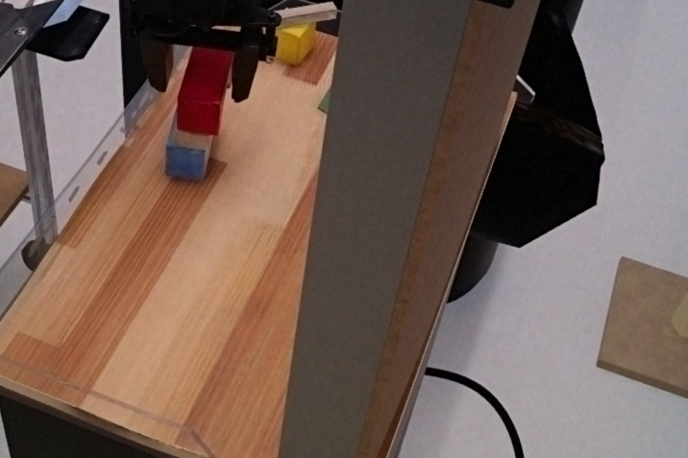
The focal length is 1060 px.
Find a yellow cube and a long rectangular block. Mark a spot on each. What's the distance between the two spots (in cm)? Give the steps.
Yellow cube: pixel (299, 42), depth ≈ 82.4 cm
Long rectangular block: pixel (330, 12), depth ≈ 84.2 cm
Gap in the image plane ≈ 3.6 cm
Depth gap = 84.2 - 82.4 = 1.8 cm
Straight-line distance = √(gap in the image plane² + depth gap²) = √(3.6² + 1.8²) = 4.0 cm
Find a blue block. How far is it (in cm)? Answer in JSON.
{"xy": [182, 157], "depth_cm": 73.5}
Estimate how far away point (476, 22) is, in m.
0.337
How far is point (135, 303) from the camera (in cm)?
67.5
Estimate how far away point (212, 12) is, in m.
0.665
